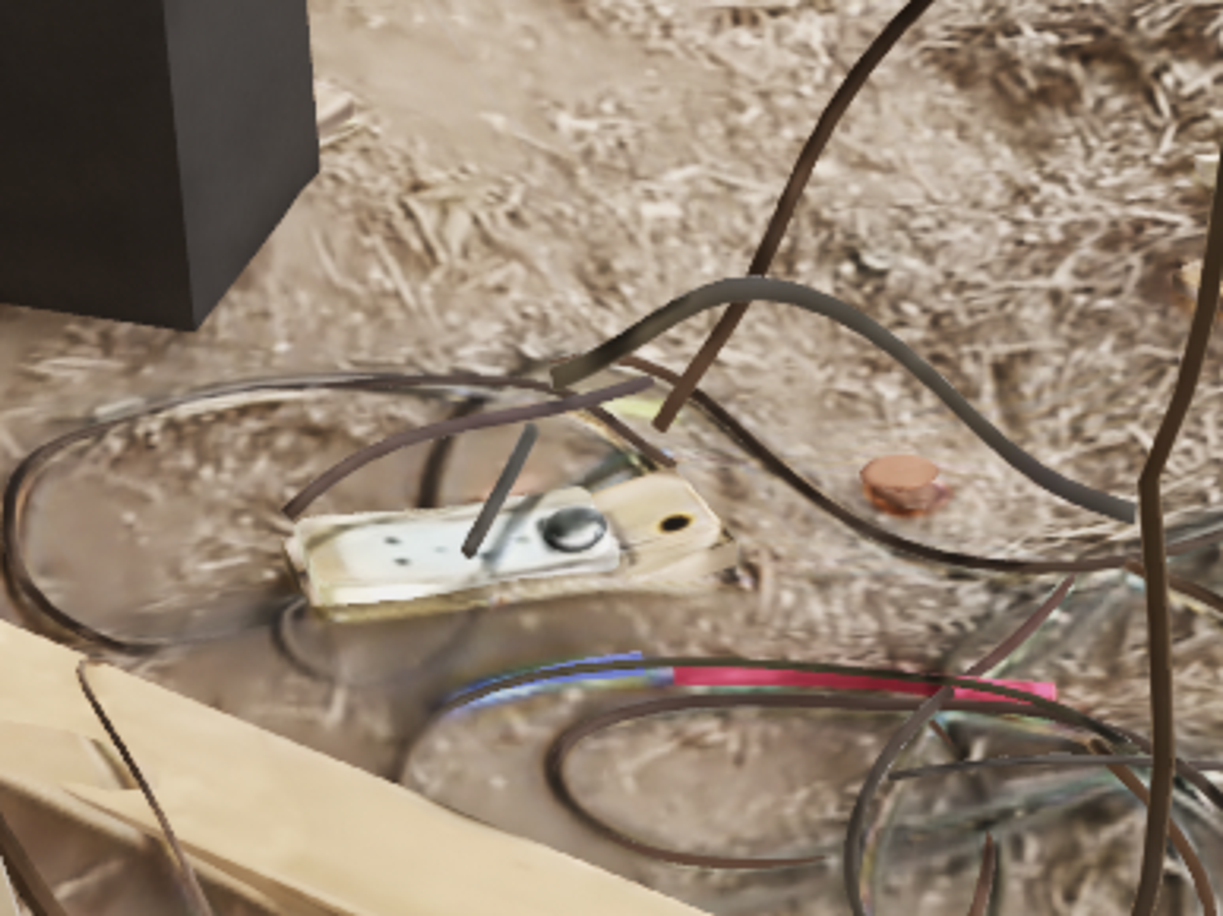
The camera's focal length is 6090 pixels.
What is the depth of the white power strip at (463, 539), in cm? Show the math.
Real size ≈ 17.6 cm
Edge pixels: (281, 552), (720, 521)
Apparent size = √((720 - 281)² + (552 - 521)²) = 440 px
Depth = focal length · real size / apparent size = 6090 · 17.6 / 440 = 243.6 cm
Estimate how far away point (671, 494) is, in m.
2.484
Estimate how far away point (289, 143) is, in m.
2.625
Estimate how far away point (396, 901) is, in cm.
222.4
